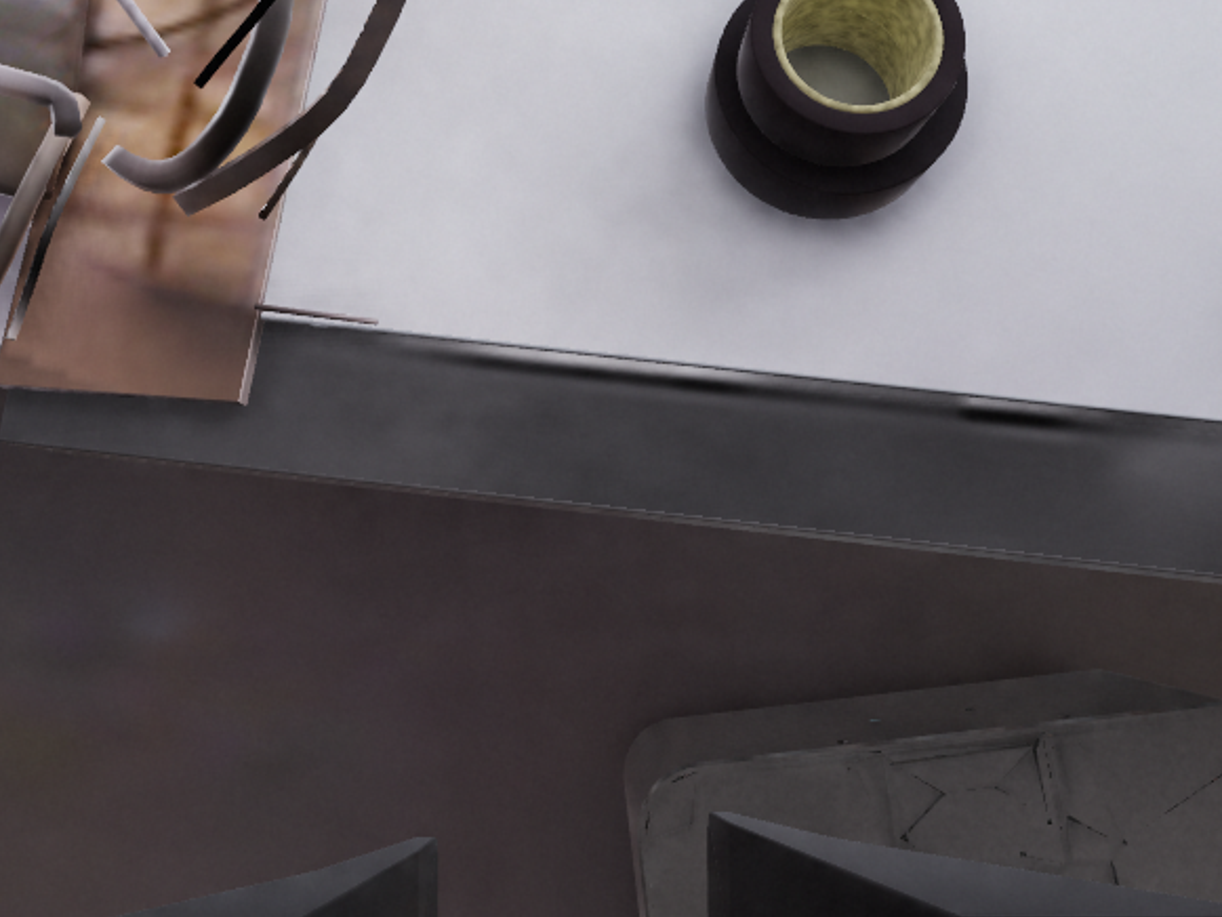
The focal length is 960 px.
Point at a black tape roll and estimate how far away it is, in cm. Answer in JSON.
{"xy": [915, 17], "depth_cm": 22.1}
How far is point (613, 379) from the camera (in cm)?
24.1
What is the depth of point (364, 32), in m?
0.146
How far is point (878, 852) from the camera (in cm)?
7.9
